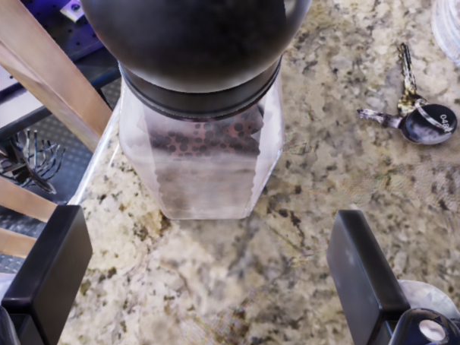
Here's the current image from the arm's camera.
The Euclidean distance from the gripper fingertips to the surface at <360, 179> is 145 mm.
The camera depth at the surface at <337, 302> is 212 mm.
